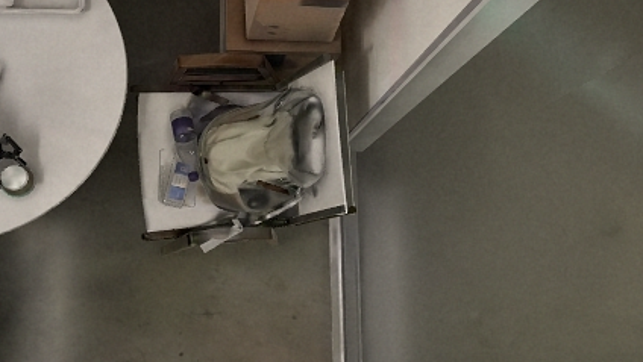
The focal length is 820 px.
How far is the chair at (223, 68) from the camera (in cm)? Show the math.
Real size ≈ 29.4 cm
Opposite edges: (171, 68), (272, 68)
Apparent size = 272 - 171 = 101 px
Depth = focal length * real size / apparent size = 820 * 29.4 / 101 = 238.7 cm
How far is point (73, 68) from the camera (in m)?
2.27
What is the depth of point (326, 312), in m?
3.07
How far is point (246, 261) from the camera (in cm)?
302.3
